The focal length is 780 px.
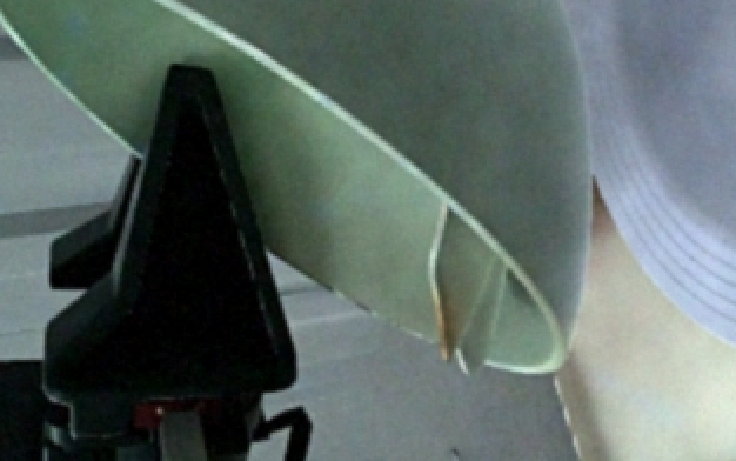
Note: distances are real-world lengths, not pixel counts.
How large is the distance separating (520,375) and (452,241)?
426 mm

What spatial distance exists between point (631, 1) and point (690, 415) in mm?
175

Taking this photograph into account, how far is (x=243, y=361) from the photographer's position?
0.220m

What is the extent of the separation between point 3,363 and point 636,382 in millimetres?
262

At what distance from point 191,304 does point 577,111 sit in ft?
0.426

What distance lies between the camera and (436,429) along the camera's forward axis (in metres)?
0.803

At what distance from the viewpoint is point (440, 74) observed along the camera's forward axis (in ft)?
0.374

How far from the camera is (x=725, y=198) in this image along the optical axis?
246mm

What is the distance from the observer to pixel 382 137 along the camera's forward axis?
10.6 cm

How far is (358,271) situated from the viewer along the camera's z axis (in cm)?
22.8

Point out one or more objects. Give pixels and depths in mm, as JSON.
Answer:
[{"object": "bowl", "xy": [396, 76], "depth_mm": 110}]

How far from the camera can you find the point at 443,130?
0.364 ft

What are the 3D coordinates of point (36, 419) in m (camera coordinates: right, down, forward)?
(-0.093, 0.055, 0.245)

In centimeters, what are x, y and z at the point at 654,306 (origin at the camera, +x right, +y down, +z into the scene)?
(13.0, 3.4, 33.6)

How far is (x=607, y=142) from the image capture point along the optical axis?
0.296 metres
